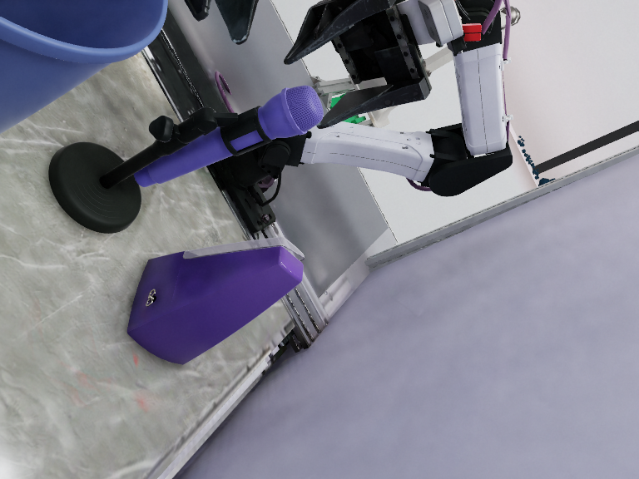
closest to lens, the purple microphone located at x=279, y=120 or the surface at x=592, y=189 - the purple microphone located at x=279, y=120
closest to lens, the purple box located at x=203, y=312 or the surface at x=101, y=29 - the surface at x=101, y=29
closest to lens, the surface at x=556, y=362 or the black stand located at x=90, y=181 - the surface at x=556, y=362
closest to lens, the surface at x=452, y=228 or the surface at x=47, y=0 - the surface at x=47, y=0
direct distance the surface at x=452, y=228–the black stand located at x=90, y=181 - 67 cm
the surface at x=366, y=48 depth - 61 cm
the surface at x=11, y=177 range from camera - 55 cm
